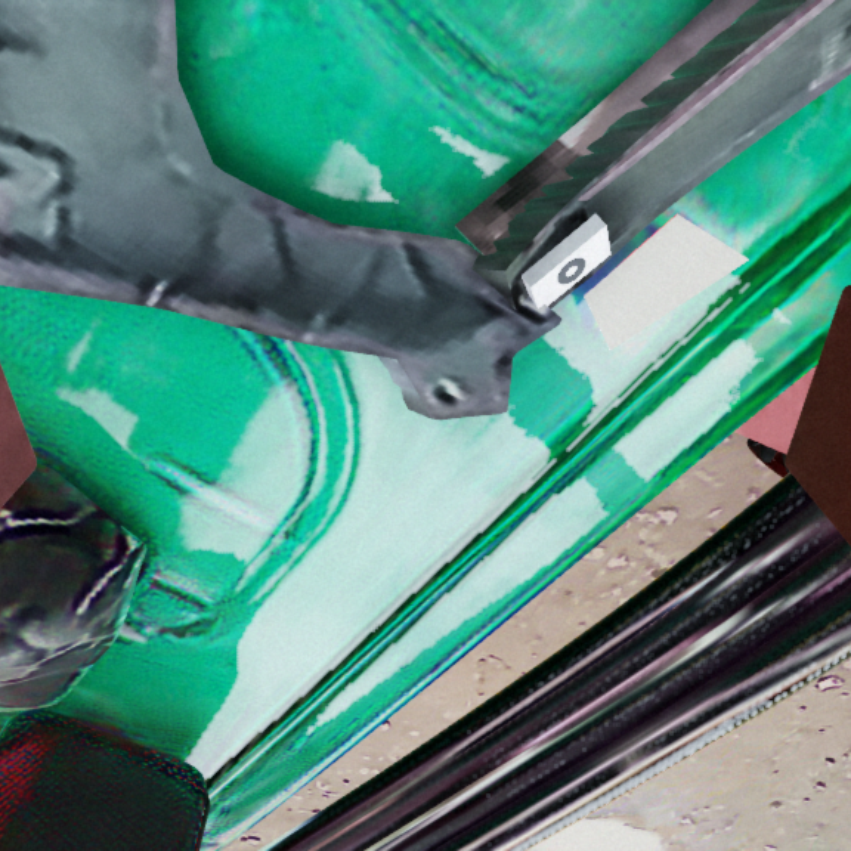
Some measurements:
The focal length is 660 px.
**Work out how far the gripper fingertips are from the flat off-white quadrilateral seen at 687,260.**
The gap is 11.1 centimetres.

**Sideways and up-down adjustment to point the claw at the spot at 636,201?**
Slide 4.9 centimetres right and 0.1 centimetres up.

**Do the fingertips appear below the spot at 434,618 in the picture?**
No.

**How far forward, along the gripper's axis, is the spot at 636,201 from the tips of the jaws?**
Still 8.5 centimetres.

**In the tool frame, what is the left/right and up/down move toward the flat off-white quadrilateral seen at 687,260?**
You'd move 6.5 centimetres right and 1.4 centimetres down.

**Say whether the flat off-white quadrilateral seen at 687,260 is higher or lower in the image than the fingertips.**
The flat off-white quadrilateral seen at 687,260 is higher in the image.

